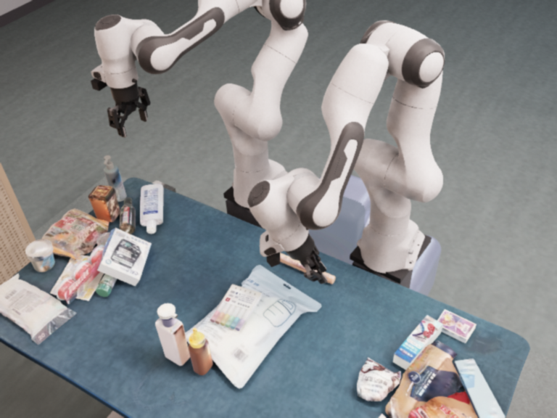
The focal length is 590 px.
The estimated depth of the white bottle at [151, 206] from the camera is 6.4 feet.
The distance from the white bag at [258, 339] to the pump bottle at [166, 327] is 0.8 feet.
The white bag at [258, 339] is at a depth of 5.1 feet.
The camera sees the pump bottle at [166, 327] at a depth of 4.7 feet.
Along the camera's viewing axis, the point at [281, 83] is 5.7 feet out.
